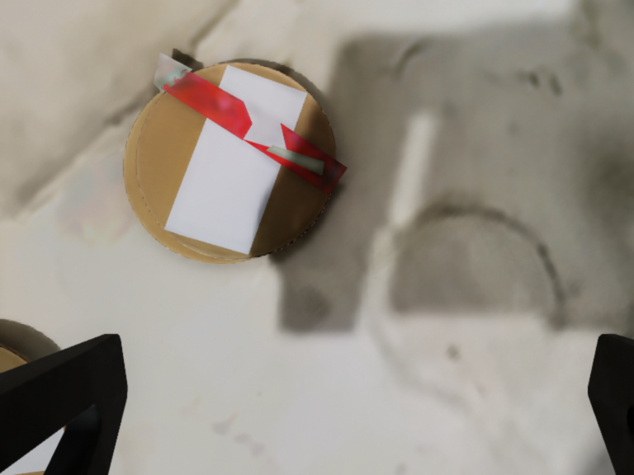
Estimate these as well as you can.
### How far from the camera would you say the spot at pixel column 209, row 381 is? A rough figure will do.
about 7 inches

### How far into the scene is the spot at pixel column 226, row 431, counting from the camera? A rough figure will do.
about 7 inches

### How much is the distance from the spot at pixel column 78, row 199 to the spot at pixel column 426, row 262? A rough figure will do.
about 4 inches

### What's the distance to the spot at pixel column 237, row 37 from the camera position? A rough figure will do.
about 7 inches

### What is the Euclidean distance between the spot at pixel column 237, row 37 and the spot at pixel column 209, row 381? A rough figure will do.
about 4 inches

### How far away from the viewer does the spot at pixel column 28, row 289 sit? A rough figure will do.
about 7 inches

